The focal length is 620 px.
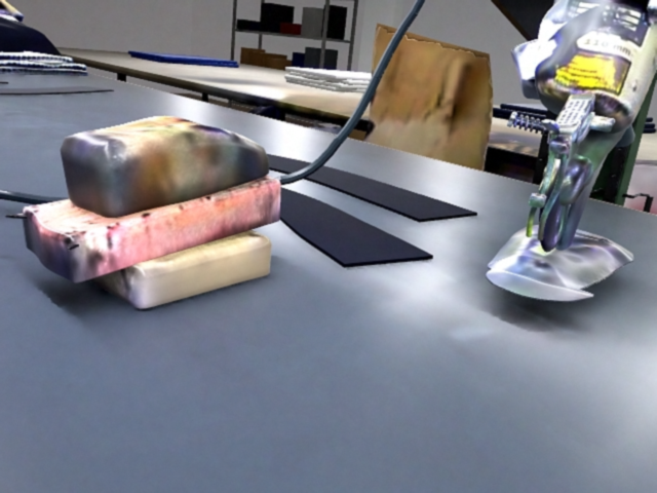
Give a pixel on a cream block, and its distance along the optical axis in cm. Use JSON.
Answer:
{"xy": [187, 275], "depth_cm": 34.5}

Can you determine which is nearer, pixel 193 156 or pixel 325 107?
pixel 193 156

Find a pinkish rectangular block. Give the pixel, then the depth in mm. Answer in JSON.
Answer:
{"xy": [75, 241], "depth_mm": 299}

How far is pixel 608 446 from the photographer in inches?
10.04

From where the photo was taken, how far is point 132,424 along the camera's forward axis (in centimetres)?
23.6

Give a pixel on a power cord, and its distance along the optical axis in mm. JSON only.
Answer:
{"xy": [371, 86], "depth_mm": 464}

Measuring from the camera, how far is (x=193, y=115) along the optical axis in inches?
43.67

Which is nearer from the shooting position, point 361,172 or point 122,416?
point 122,416

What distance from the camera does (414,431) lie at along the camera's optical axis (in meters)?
0.251

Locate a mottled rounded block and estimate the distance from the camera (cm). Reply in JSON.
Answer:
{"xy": [172, 157], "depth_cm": 33.5}

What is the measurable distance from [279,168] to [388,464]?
52.0 cm

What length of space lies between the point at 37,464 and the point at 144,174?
6.41 inches

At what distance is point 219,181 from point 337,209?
8.52 inches

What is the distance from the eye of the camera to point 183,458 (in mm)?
220

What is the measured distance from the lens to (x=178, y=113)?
111.4 centimetres

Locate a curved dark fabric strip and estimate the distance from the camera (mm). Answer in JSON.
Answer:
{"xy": [431, 212], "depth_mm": 592}

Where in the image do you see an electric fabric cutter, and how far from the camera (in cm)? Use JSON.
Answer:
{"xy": [575, 41], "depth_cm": 36.4}

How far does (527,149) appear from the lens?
1.771 m

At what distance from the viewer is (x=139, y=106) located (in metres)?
1.154

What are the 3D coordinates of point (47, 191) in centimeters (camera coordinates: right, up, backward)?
(-24.3, 4.8, -53.4)

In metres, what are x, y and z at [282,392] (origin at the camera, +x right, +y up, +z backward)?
(-0.020, -0.064, -0.268)

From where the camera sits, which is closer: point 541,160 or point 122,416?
point 122,416

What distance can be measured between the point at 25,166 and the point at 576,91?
511mm
